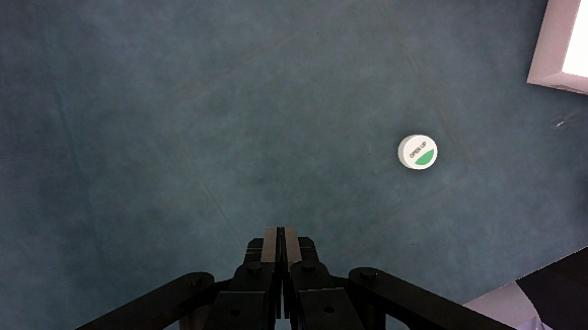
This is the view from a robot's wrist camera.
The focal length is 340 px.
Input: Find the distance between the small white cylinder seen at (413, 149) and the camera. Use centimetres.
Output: 30.4 cm
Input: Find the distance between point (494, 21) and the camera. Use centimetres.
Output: 31.3 cm
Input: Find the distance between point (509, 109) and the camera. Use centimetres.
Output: 32.0 cm
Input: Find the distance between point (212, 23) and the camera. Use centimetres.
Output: 30.3 cm
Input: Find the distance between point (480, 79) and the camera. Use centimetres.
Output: 31.7 cm
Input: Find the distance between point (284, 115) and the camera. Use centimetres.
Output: 31.2 cm
